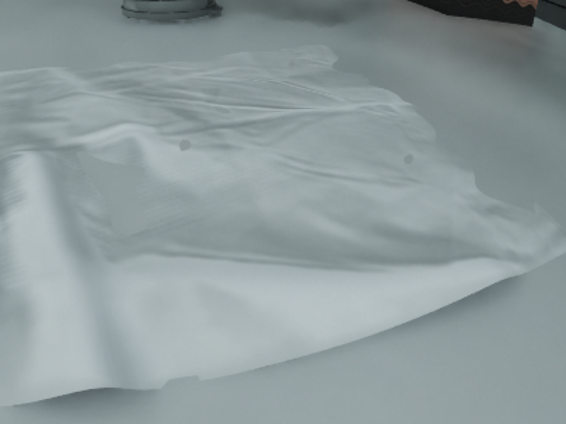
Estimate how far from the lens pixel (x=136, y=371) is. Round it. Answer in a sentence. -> In this image, the depth of pixel (x=136, y=371) is roughly 0.08 metres.
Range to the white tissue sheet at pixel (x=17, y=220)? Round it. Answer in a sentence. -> Seen from the camera, the white tissue sheet at pixel (x=17, y=220) lies at a depth of 0.10 metres.
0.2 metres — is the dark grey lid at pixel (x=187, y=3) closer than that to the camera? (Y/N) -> N
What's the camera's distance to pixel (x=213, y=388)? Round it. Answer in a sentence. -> Pixel (x=213, y=388) sits 0.08 metres from the camera.
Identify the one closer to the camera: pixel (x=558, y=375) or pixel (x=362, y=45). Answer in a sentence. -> Of pixel (x=558, y=375) and pixel (x=362, y=45), the one in front from the camera's view is pixel (x=558, y=375).
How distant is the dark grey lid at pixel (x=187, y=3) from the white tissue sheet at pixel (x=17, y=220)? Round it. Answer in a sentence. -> The straight-line distance between the white tissue sheet at pixel (x=17, y=220) and the dark grey lid at pixel (x=187, y=3) is 0.26 metres.
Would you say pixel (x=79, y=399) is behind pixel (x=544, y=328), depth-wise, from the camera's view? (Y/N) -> N
